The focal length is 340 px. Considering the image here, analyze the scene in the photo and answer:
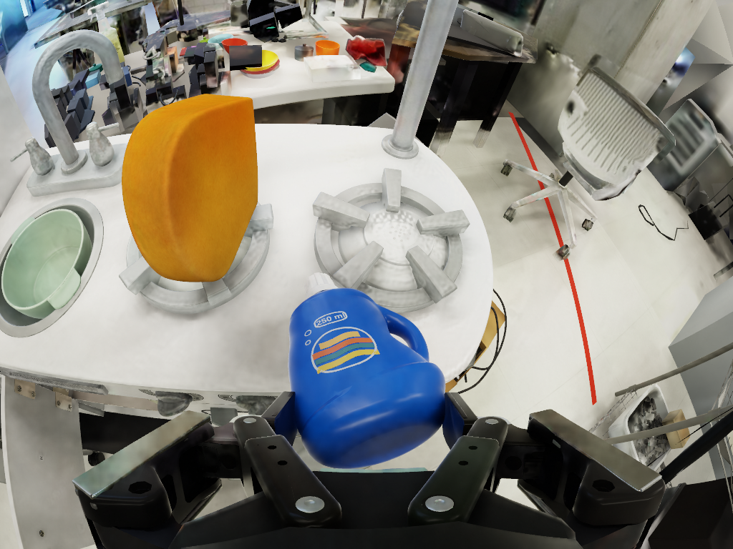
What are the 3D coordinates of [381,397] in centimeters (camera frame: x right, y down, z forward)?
(0.6, 4.9, 12.9)

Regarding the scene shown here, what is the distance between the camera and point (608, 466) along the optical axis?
61 millimetres

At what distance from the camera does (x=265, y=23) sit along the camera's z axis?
950mm

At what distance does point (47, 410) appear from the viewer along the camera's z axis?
0.299 meters

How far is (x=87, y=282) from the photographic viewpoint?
0.229m

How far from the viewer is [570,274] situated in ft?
5.007

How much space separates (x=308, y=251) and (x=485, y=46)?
1165 mm

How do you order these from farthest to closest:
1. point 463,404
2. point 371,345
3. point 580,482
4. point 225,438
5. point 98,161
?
point 98,161, point 371,345, point 463,404, point 225,438, point 580,482

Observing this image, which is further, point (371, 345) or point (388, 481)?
point (371, 345)

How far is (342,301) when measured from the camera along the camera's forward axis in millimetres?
182

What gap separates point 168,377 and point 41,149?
320mm

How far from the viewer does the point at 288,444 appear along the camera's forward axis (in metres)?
0.081

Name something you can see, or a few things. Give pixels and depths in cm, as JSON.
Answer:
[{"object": "light green bowl", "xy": [41, 284], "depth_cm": 25.2}, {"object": "blue toy", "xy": [346, 424], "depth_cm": 12.3}]

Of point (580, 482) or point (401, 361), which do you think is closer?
point (580, 482)

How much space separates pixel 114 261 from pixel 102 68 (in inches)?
49.70

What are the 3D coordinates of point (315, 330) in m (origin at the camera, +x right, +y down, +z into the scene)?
(-0.025, 0.028, 0.166)

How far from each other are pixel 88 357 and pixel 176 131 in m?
0.195

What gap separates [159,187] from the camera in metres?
0.139
